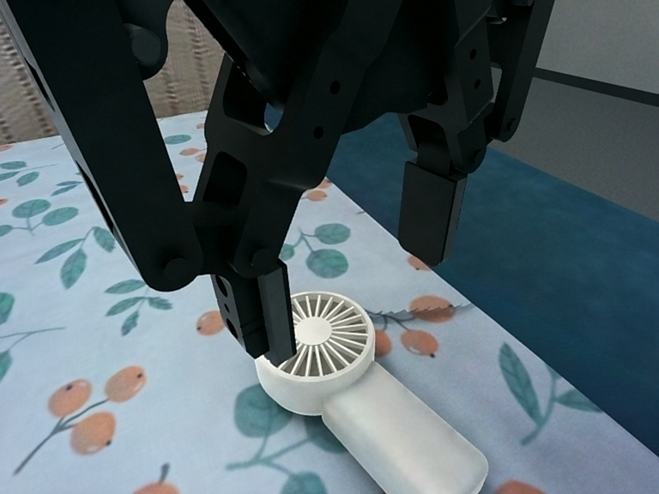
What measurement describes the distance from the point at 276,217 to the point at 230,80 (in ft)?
0.112

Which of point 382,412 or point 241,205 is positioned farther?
point 382,412

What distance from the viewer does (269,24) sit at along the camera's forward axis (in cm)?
7.1

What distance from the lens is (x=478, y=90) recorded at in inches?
4.28

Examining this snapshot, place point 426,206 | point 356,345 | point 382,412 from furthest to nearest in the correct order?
point 356,345
point 382,412
point 426,206

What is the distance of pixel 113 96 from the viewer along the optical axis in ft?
0.197

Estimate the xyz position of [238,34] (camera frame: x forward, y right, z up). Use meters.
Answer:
(0.072, -0.016, 0.038)

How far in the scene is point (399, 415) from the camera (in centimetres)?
17.6

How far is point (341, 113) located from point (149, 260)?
4.7cm

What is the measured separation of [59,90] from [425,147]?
110mm

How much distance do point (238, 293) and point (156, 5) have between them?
61 millimetres

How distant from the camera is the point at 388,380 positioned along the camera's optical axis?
191 mm

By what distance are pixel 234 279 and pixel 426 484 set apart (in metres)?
0.115

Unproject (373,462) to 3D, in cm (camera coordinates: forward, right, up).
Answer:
(16.7, 1.8, -8.8)

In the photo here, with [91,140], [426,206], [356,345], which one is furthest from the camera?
[356,345]

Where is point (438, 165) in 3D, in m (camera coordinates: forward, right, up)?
(0.139, 0.037, 0.028)

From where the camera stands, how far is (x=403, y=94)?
10.0cm

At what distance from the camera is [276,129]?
0.264ft

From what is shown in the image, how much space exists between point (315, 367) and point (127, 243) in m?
0.137

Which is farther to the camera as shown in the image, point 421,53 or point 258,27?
point 421,53

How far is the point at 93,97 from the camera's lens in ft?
0.192

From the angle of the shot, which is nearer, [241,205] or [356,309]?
[241,205]

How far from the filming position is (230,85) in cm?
9.5
